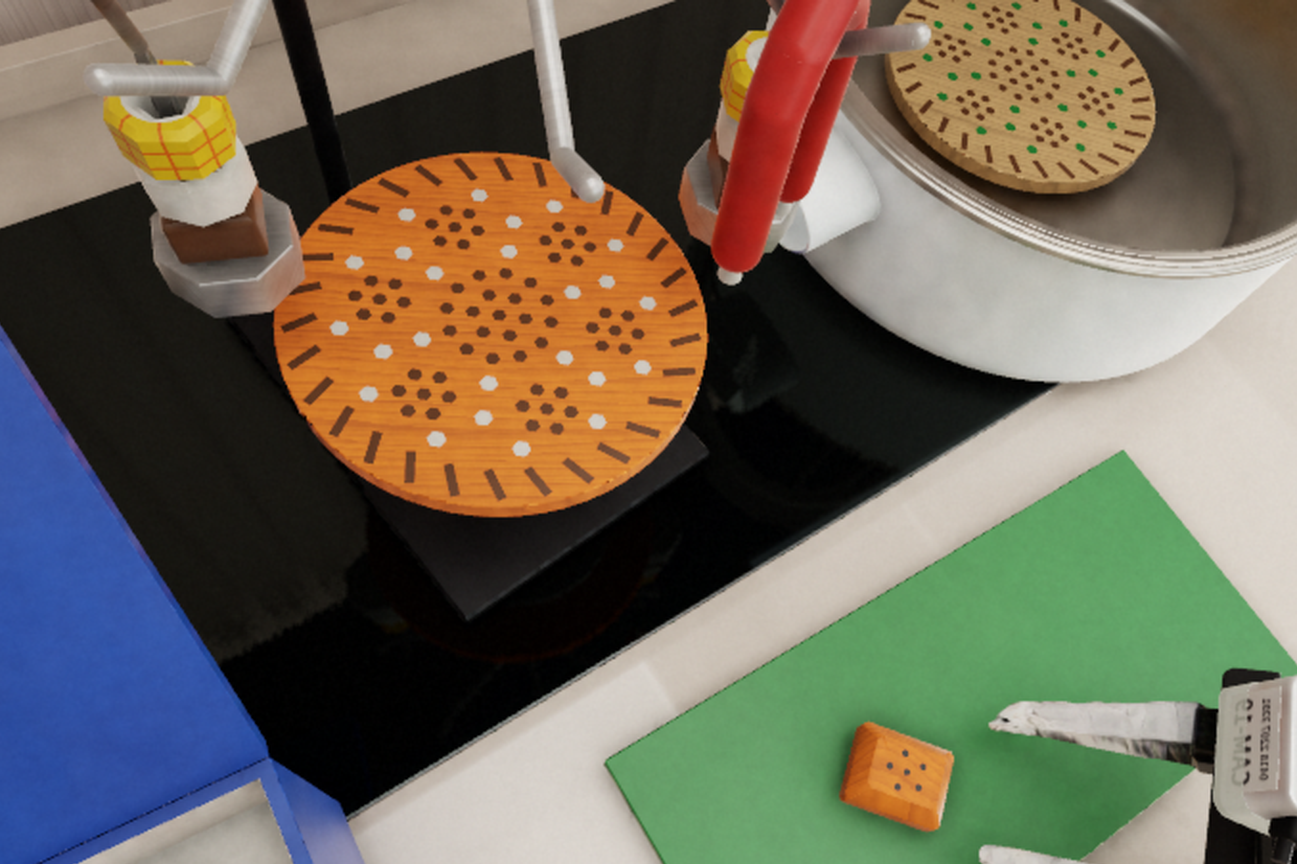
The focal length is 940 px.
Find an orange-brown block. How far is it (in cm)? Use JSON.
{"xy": [886, 773], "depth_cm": 40.5}
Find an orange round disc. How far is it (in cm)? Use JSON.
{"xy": [422, 355], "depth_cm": 35.2}
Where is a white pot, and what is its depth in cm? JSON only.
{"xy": [933, 265], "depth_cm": 45.8}
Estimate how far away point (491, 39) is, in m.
0.562
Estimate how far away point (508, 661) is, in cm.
42.0
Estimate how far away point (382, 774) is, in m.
0.393
